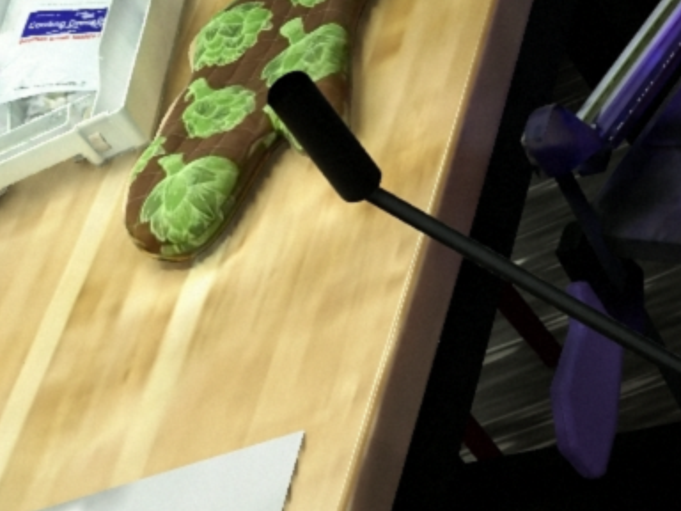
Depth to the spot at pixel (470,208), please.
Approximately 5.4 feet.

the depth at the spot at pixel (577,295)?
Estimated at 5.7 feet.

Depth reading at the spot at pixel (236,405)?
It's 5.2 feet away.

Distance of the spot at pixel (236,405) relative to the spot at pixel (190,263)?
0.6 feet

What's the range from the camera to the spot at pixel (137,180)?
The camera is 5.8 feet from the spot at pixel (137,180).

